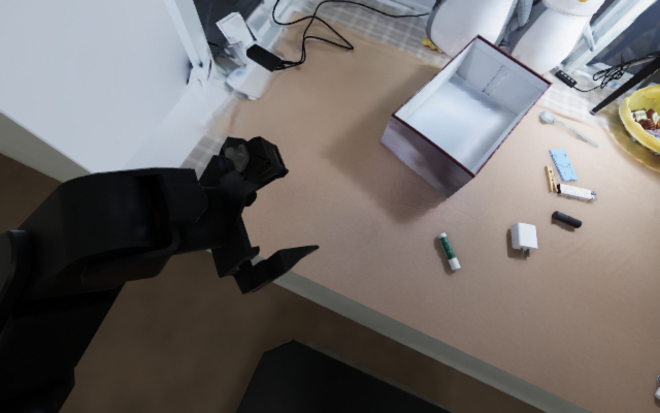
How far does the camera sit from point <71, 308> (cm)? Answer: 22.6 cm.
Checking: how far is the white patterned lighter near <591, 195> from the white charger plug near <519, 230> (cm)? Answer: 21.6 cm.
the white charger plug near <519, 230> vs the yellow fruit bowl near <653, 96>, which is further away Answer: The yellow fruit bowl.
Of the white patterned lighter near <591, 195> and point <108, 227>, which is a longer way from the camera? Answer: The white patterned lighter near <591, 195>.
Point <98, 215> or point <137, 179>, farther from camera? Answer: Point <137, 179>.
